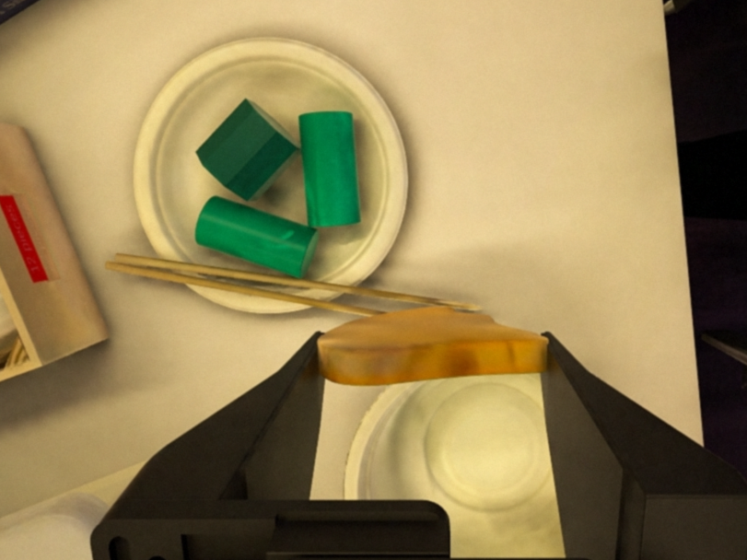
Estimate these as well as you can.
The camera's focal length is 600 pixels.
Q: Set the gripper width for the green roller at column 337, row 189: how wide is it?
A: roughly 29 mm
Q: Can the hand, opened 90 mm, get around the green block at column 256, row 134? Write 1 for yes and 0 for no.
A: 1
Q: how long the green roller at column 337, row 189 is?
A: roughly 59 mm
